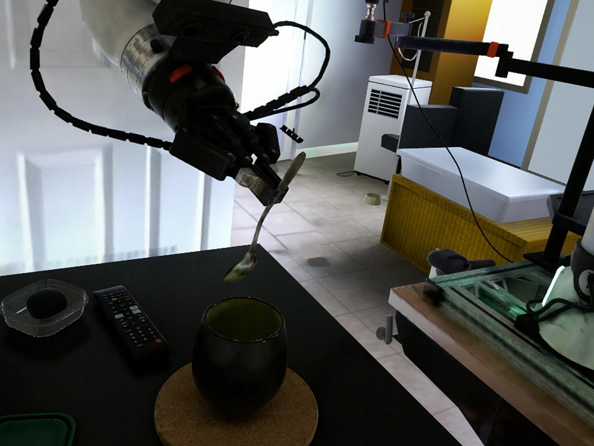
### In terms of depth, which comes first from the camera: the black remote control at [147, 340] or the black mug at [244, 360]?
black mug

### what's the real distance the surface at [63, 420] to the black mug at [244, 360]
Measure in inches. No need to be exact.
8

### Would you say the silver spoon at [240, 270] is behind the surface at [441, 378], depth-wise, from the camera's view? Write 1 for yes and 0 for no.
0

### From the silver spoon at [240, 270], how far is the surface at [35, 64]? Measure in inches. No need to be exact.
10

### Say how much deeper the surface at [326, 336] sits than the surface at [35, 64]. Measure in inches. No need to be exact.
11

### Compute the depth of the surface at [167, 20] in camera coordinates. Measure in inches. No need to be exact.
18

